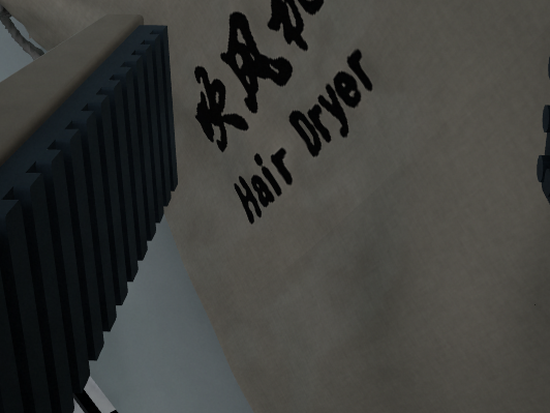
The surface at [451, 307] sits 24.3 centimetres from the camera.
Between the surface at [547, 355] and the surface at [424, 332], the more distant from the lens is the surface at [424, 332].
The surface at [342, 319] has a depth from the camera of 29.2 centimetres.
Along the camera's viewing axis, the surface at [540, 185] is 20.1 centimetres out.
